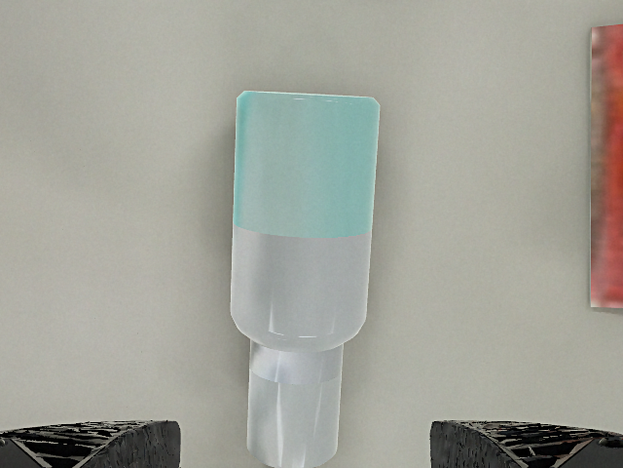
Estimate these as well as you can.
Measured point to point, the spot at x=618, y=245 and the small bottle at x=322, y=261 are 0.10 m apart.
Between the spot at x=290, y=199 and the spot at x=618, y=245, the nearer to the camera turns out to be the spot at x=290, y=199.
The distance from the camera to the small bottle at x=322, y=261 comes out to 0.20 m.
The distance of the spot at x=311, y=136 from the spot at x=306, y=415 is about 0.08 m.
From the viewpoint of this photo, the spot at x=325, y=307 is 0.20 m away.
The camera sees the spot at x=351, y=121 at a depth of 0.19 m.
